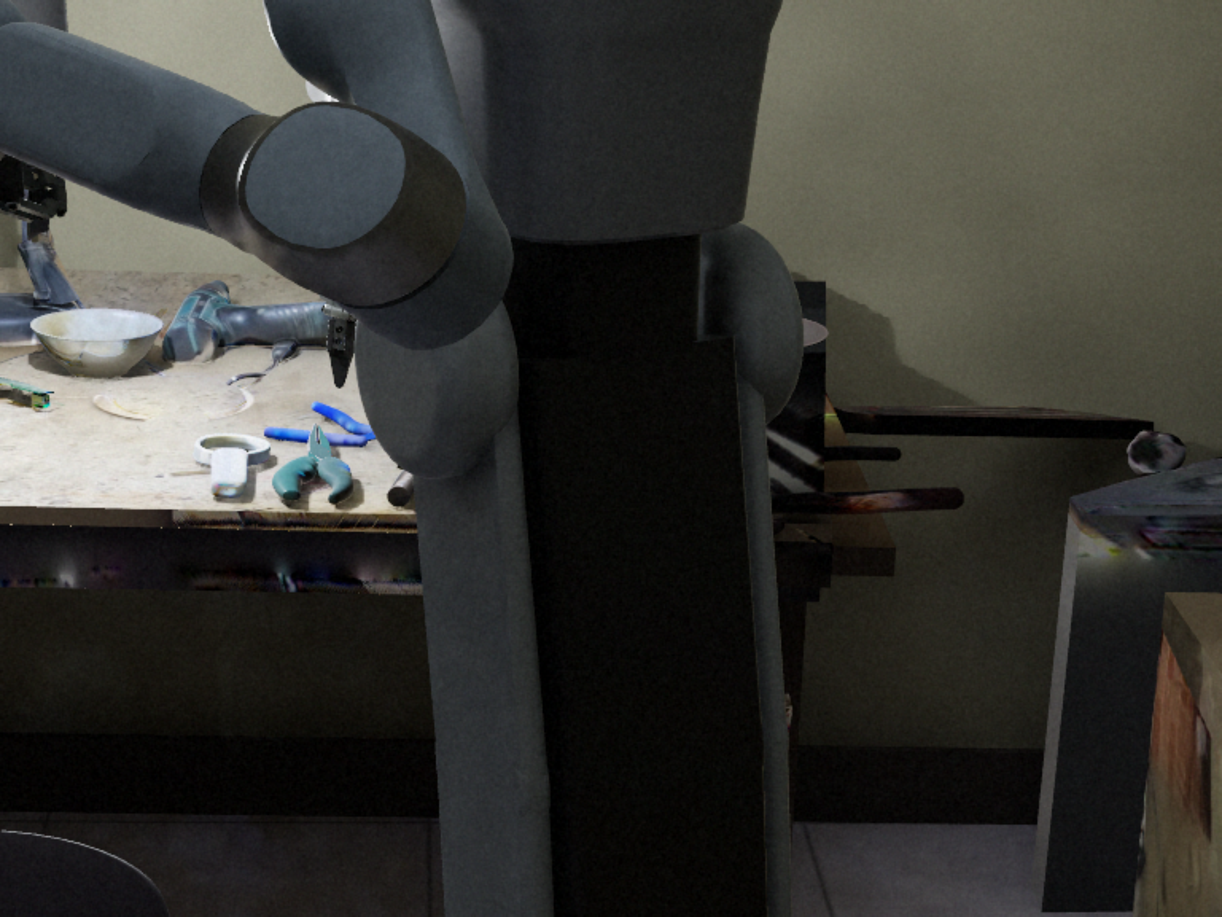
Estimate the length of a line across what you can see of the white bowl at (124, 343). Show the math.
Real size ≈ 9.8 cm
Edges: (41, 343), (152, 343)
Size in the image = 152 - 41 = 111 px
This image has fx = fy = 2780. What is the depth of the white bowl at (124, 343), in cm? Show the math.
Depth = focal length · real size / size in the image = 2780 · 9.8 / 111 = 245.4 cm
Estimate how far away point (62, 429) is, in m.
2.351
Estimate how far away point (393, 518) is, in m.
2.168
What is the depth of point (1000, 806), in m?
3.132
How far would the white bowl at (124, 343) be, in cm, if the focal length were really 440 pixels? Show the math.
Depth = focal length · real size / size in the image = 440 · 9.8 / 111 = 38.8 cm
